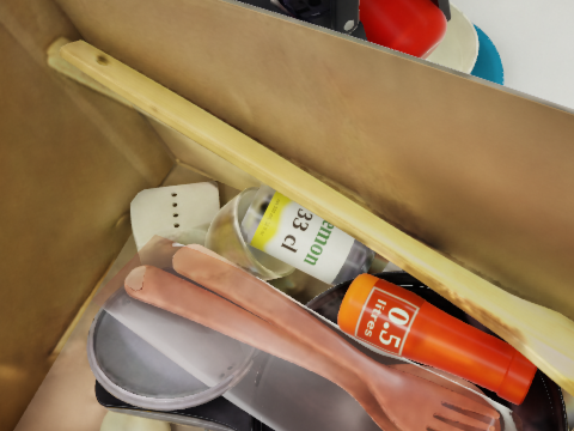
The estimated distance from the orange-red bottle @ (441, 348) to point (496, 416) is 3.0cm.
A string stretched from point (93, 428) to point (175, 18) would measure 19.3cm.
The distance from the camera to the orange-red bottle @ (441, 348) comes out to 25.1cm.
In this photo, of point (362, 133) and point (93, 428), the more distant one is point (93, 428).
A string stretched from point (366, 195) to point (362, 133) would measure 5.0cm.
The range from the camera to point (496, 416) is 24.2cm.
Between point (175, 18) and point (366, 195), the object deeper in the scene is point (366, 195).
